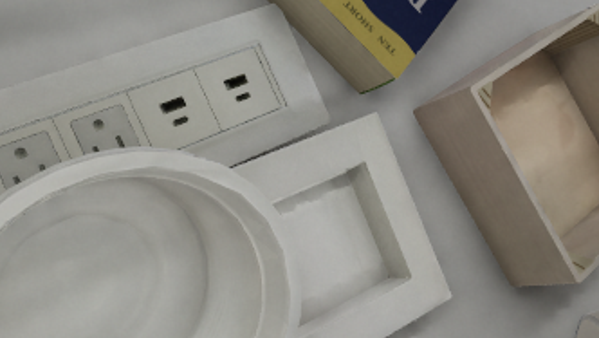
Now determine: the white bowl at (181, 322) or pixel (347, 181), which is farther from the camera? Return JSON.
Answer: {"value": "pixel (347, 181)"}
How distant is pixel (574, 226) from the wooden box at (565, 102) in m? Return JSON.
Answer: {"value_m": 0.089}
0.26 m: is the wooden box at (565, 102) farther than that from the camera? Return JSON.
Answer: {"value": true}
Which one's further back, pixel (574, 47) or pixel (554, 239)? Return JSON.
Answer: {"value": "pixel (574, 47)"}
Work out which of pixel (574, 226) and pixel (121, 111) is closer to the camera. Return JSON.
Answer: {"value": "pixel (121, 111)"}
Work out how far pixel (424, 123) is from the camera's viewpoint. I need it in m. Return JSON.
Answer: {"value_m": 0.484}
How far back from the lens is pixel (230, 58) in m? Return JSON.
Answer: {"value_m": 0.440}
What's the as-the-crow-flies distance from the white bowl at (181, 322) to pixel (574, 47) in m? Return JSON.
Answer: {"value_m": 0.319}
